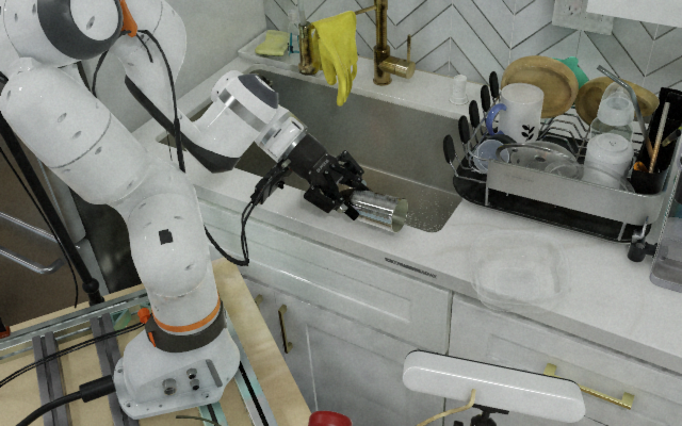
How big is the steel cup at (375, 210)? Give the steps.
Actual size ≈ 10.9 cm
Edge pixels: (350, 205), (407, 217)
Apparent size = √((407 − 350)² + (217 − 205)²) = 58 px
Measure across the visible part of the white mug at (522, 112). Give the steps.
Actual size ≈ 9.6 cm
Edge pixels: (493, 107), (540, 116)
Apparent size = √((540 − 493)² + (116 − 107)²) = 48 px
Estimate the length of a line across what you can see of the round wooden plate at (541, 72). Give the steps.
Actual size ≈ 14.9 cm
Edge pixels: (511, 62), (572, 104)
Apparent size = √((572 − 511)² + (104 − 62)²) = 74 px
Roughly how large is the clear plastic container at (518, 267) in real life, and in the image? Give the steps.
Actual size ≈ 16.4 cm
Edge pixels: (468, 271), (570, 271)
Apparent size = 570 − 468 = 102 px
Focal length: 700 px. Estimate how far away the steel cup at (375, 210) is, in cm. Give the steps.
Distance from the camera = focal length × actual size / apparent size = 700 × 10.9 / 58 = 131.6 cm
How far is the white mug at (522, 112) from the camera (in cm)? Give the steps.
Distance from the camera = focal length × actual size / apparent size = 700 × 9.6 / 48 = 140.0 cm
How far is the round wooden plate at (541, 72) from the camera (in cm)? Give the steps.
Distance from the camera = focal length × actual size / apparent size = 700 × 14.9 / 74 = 140.9 cm
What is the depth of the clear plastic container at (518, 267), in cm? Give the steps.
Distance from the camera = focal length × actual size / apparent size = 700 × 16.4 / 102 = 112.5 cm
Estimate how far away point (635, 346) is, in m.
1.10
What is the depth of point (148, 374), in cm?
117.1
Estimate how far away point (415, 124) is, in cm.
170.7
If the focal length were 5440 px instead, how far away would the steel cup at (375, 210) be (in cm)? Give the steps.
Distance from the camera = focal length × actual size / apparent size = 5440 × 10.9 / 58 = 1022.3 cm
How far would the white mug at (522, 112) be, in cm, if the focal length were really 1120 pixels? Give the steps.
Distance from the camera = focal length × actual size / apparent size = 1120 × 9.6 / 48 = 224.0 cm
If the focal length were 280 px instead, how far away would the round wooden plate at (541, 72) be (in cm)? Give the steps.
Distance from the camera = focal length × actual size / apparent size = 280 × 14.9 / 74 = 56.4 cm
